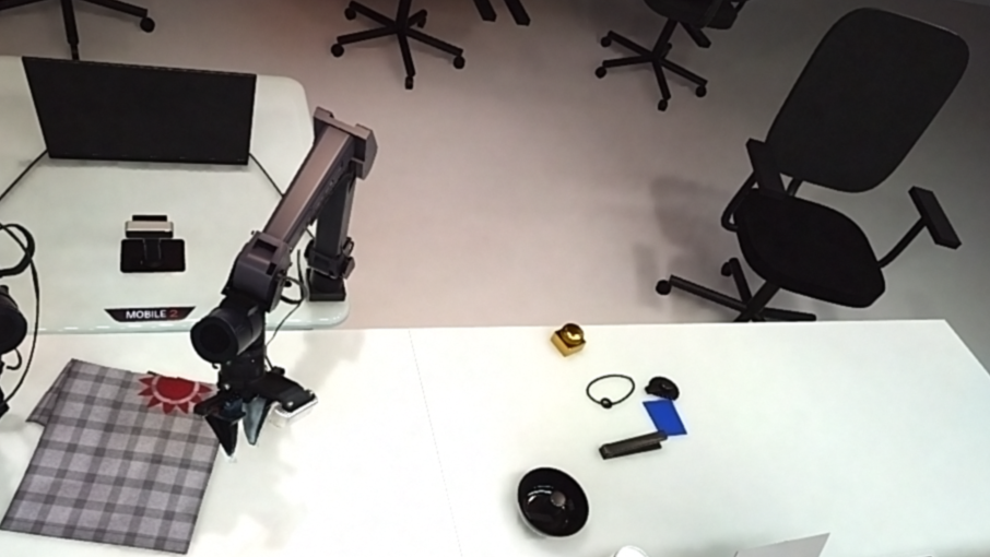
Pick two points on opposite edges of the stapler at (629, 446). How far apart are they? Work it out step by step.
True size ≈ 13.0 cm
Edges: (599, 454), (667, 438)
Size in the image = √((667 − 599)² + (454 − 438)²) = 70 px
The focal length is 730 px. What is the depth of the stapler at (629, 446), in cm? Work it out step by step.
Depth = focal length × true size ÷ size in the image = 730 × 13.0 ÷ 70 = 135.6 cm
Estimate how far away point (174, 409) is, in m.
1.132
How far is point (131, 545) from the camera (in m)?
0.994
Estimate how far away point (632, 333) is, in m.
1.523
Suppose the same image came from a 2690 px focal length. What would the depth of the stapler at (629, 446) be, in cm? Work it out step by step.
Depth = focal length × true size ÷ size in the image = 2690 × 13.0 ÷ 70 = 499.6 cm
